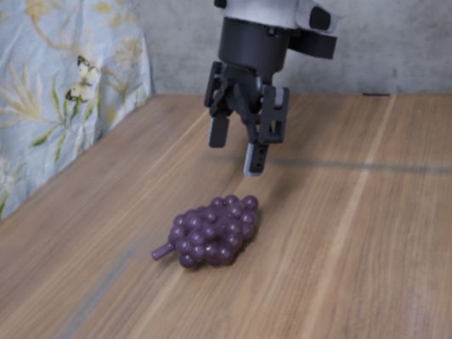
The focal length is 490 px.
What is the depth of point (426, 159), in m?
0.679
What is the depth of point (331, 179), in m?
0.680
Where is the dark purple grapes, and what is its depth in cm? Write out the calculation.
Location: (214, 233)
Endpoints: (155, 260), (254, 214)
Apparent span = √((254 - 155)² + (260 - 214)²) = 109 px
Actual span ≈ 12.7 cm
Distance = focal length · actual span / apparent span = 490 · 12.7 / 109 = 57.1 cm
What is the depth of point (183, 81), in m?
1.053
